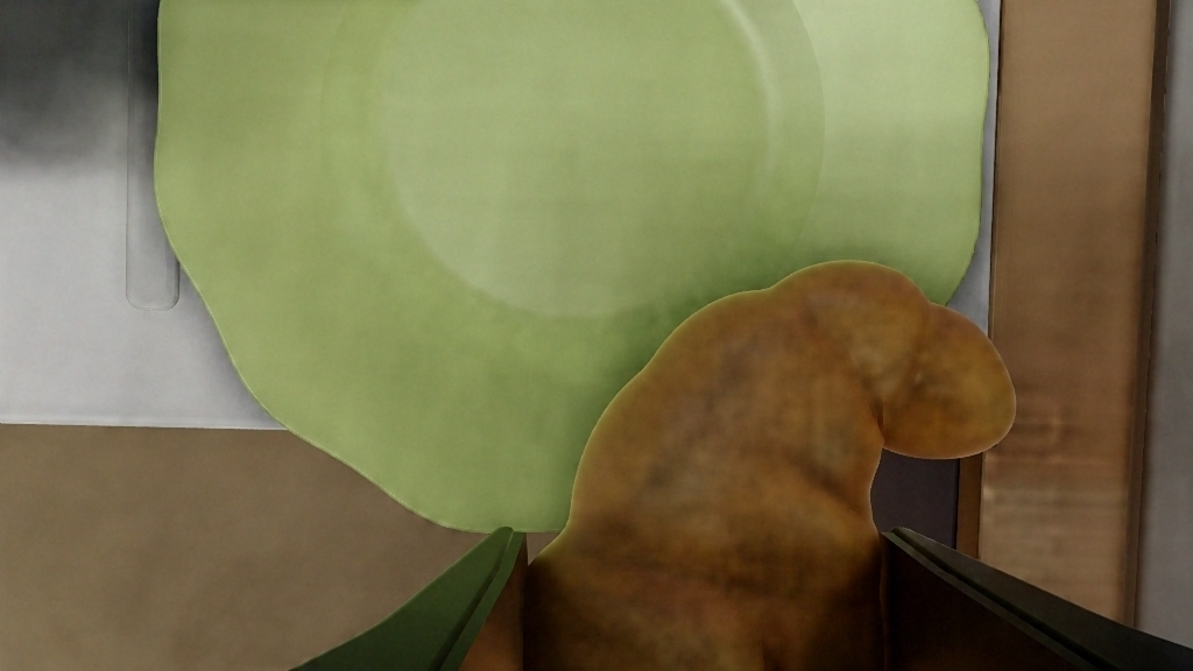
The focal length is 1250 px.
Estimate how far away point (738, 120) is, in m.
0.150
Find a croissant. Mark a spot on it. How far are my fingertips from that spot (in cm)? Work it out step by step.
Where the fingertips would meet: at (688, 561), depth ≈ 11.7 cm
Croissant: at (717, 578), depth ≈ 10.3 cm
Forward = object depth - fingertip depth = 10.3 - 11.7 = -1.4 cm
Right of the fingertips ≈ 0.1 cm
Down from the fingertips ≈ -0.1 cm
Total distance = √(forward² + right² + down²) = √((-1.4)² + 0.1² + (-0.1)²) = 1.4 cm
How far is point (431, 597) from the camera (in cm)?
8.4
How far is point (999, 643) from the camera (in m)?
0.082
